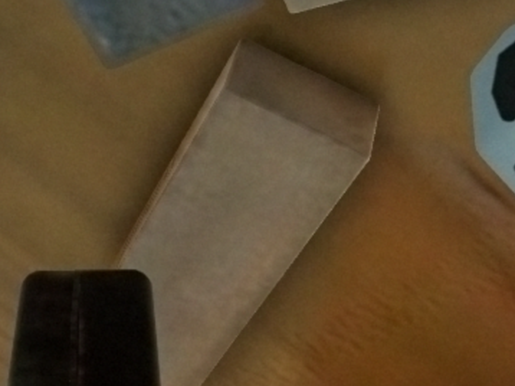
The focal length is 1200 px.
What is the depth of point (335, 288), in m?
0.224
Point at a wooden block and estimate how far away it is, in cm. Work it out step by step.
Pixel: (204, 272)
Endpoints: (156, 186), (291, 263)
Apparent span = sqrt((291 - 156)^2 + (263 - 186)^2) = 155 px
True span: about 2.7 cm
Distance from the camera = focal length * true span / apparent span = 1200 * 2.7 / 155 = 20.9 cm
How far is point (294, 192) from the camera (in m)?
0.193
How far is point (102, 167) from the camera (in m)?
0.221
